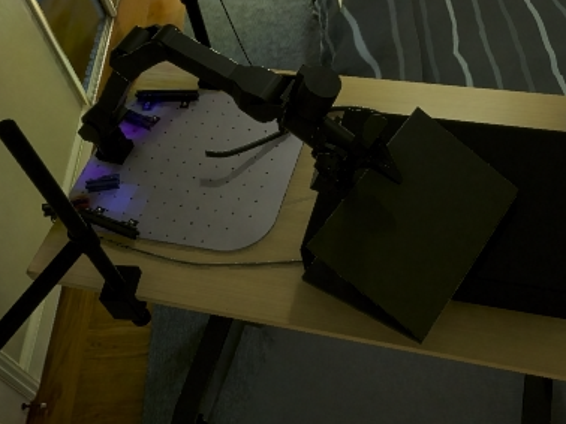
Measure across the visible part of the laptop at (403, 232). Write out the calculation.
Physical size ≈ 34.7 cm
Edge pixels: (355, 309), (461, 142)
Size in the image = √((461 - 355)² + (309 - 142)²) = 198 px
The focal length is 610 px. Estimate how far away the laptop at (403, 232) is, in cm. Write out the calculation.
Distance = focal length · physical size / size in the image = 610 · 34.7 / 198 = 106.9 cm
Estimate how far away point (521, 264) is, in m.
1.005
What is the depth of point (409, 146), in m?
1.021
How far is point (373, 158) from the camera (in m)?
0.948
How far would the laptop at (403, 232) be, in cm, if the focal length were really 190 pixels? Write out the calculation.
Distance = focal length · physical size / size in the image = 190 · 34.7 / 198 = 33.3 cm
